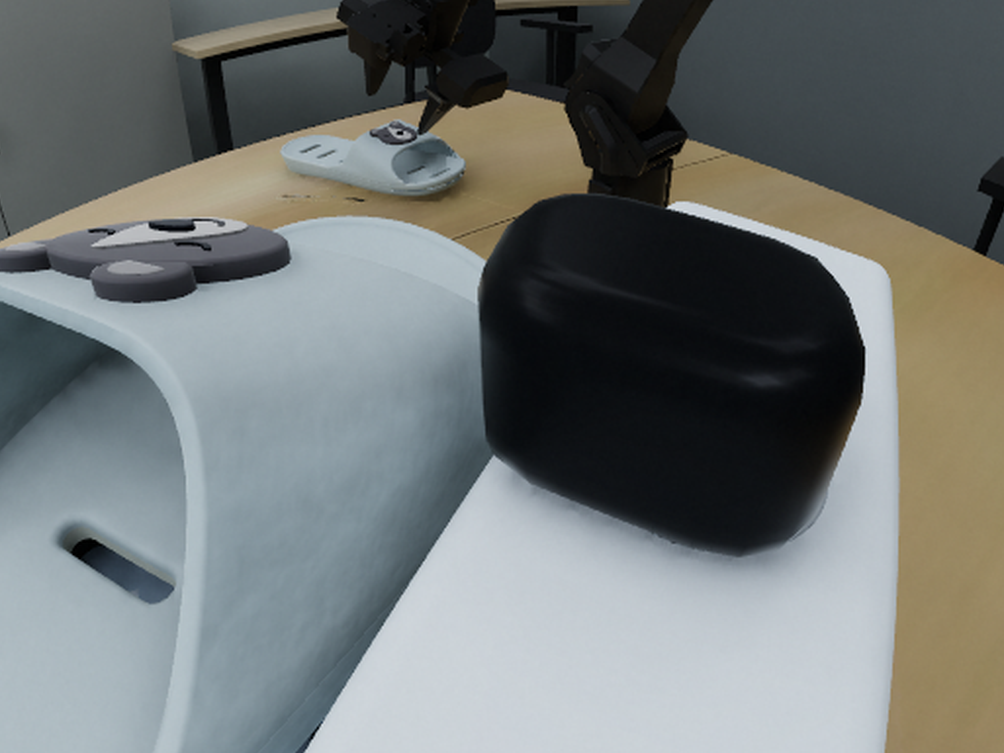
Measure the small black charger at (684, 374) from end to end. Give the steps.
Actual size ≈ 3.7 cm
Endpoints: (477, 293), (847, 438)
Size in the image = √((847 - 477)² + (438 - 293)²) = 397 px
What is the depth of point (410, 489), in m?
0.085
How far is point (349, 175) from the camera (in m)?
0.631
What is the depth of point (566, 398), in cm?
6.4
